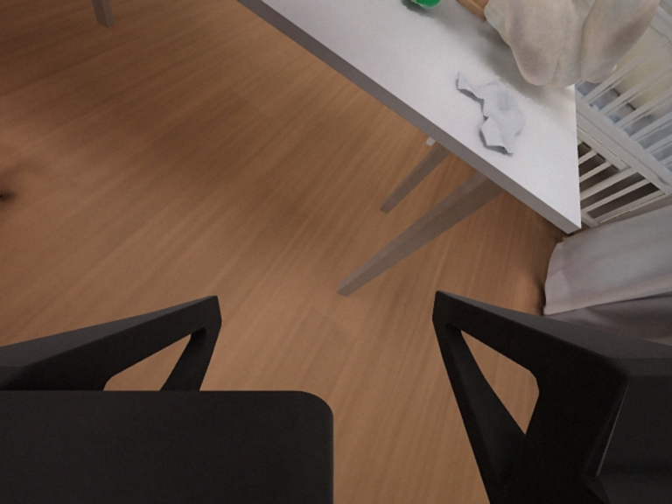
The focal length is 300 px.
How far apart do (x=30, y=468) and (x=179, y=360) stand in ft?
0.23

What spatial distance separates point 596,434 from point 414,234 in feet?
2.00

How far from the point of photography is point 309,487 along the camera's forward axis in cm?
3.5

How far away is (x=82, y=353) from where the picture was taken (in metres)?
0.06

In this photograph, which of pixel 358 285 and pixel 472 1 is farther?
pixel 358 285

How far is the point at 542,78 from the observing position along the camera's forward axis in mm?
481

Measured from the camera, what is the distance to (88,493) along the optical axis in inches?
1.40

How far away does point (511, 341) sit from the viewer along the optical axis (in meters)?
0.07

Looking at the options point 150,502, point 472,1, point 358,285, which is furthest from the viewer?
point 358,285

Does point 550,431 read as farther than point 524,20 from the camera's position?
No

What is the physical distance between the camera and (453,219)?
570 millimetres

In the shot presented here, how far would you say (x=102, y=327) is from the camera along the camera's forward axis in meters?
0.07

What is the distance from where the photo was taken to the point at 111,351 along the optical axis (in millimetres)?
69

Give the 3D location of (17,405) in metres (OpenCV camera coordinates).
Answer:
(-0.047, 0.023, 0.045)

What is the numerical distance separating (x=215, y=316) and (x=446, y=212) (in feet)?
1.69

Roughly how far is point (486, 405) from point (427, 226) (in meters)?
0.54

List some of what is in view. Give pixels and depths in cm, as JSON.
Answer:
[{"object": "crumpled white wipe", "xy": [496, 107], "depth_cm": 44.0}]

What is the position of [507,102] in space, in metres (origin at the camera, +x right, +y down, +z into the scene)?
(0.264, -0.229, 0.466)
